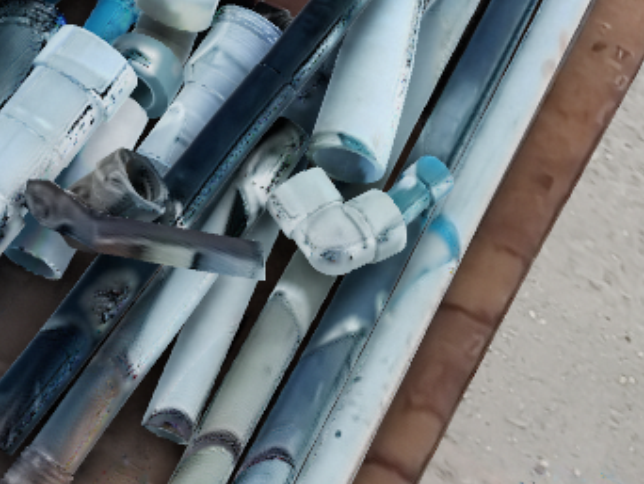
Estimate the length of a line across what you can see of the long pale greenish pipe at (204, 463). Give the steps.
Physical span ≈ 2.1 cm
Opposite edges: (184, 453), (229, 477)
Apparent span = √((229 - 184)² + (477 - 453)²) = 51 px
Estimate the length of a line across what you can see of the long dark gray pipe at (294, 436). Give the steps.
Physical span ≈ 2.3 cm
Opposite edges: (265, 421), (312, 446)
Apparent span = √((312 - 265)² + (446 - 421)²) = 53 px
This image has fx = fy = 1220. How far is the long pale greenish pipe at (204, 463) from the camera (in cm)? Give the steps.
Distance from the camera = focal length · physical span / apparent span = 1220 · 2.1 / 51 = 50.2 cm
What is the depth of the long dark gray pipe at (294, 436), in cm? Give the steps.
Distance from the camera = focal length · physical span / apparent span = 1220 · 2.3 / 53 = 52.9 cm
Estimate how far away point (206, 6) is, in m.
0.559
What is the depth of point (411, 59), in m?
0.567
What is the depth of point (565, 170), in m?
0.616
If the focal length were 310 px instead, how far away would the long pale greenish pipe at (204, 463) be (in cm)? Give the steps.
Distance from the camera = focal length · physical span / apparent span = 310 · 2.1 / 51 = 12.8 cm
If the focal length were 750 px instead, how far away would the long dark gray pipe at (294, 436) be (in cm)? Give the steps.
Distance from the camera = focal length · physical span / apparent span = 750 · 2.3 / 53 = 32.5 cm
